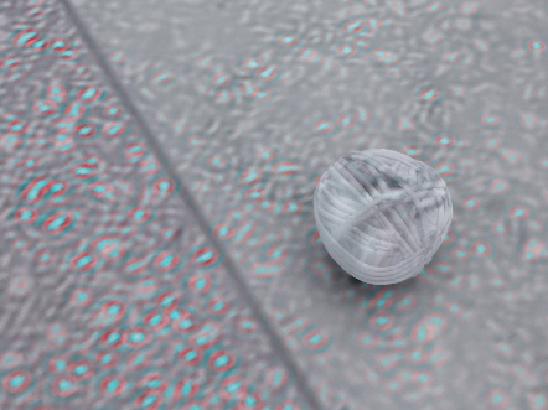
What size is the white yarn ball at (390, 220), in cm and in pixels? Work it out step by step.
Actual size ~ 7.5 cm
Edge pixels: (317, 184), (440, 245)
Size in the image = sqrt((440 - 317)**2 + (245 - 184)**2) = 137 px
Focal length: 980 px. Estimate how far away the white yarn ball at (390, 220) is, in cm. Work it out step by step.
Distance = focal length * actual size / size in the image = 980 * 7.5 / 137 = 53.6 cm
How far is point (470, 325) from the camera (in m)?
0.541
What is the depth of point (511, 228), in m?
0.575
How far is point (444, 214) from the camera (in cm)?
53.1
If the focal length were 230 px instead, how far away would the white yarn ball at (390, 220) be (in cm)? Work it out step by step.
Distance = focal length * actual size / size in the image = 230 * 7.5 / 137 = 12.6 cm
